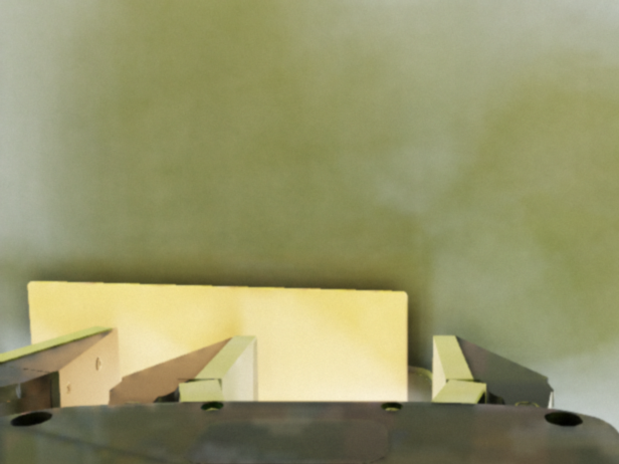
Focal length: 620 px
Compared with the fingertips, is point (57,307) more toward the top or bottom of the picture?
Top

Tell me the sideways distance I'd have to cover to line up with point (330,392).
0.006m to the left

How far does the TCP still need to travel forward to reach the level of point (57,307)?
0.031m

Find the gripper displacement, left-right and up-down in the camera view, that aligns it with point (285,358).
0.020m to the left, 0.001m up

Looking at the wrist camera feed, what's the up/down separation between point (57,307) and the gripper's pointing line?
0.014m up

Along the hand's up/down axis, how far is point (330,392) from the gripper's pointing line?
0.009m down

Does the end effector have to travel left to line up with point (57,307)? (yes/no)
Yes

